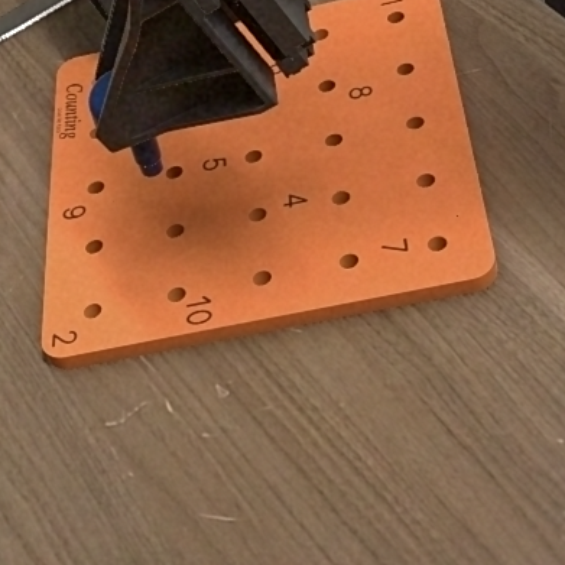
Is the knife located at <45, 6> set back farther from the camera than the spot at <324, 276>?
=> yes
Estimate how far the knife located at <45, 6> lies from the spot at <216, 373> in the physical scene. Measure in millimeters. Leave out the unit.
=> 299
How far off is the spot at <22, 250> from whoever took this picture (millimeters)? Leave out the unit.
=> 739
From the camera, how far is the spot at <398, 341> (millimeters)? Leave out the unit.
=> 652
